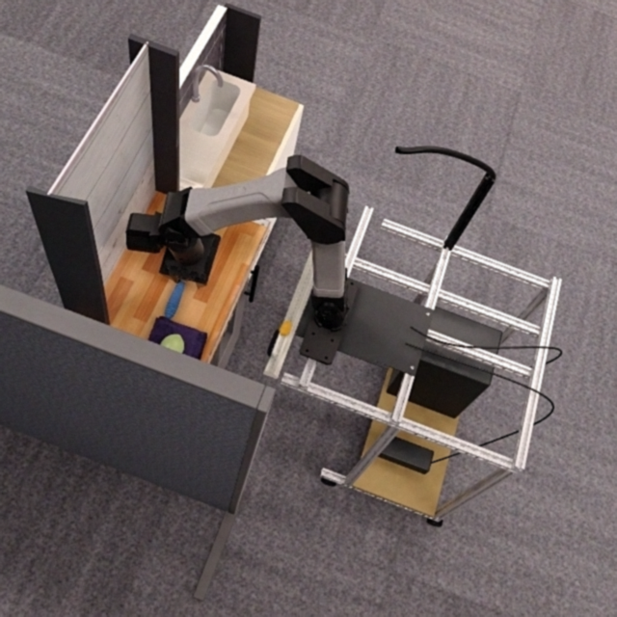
the point at (441, 105) depth from viewpoint: 2.64 m
deeper of the blue handled spoon at (174, 300) and the point at (290, 261): the point at (290, 261)
Euclidean distance the point at (312, 97) to the blue handled spoon at (174, 300): 1.36 m
depth of the point at (312, 97): 2.57 m
